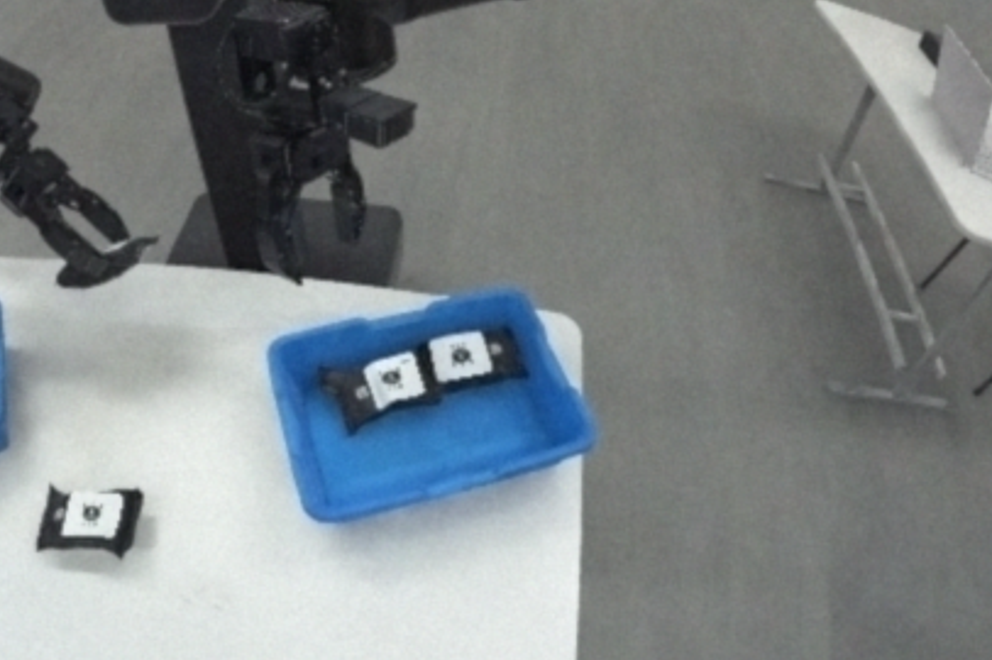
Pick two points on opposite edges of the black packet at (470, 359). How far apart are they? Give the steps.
True span: about 11.3 cm
Edges: (430, 368), (519, 349)
Span in the image = sqrt((519 - 430)^2 + (368 - 349)^2) = 91 px
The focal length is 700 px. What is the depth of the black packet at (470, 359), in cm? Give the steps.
Distance = focal length * true span / span in the image = 700 * 11.3 / 91 = 86.9 cm
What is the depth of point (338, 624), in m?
0.683
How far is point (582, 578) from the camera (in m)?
1.497
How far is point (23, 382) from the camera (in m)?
0.832
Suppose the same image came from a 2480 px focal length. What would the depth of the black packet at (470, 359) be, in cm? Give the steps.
Distance = focal length * true span / span in the image = 2480 * 11.3 / 91 = 308.0 cm
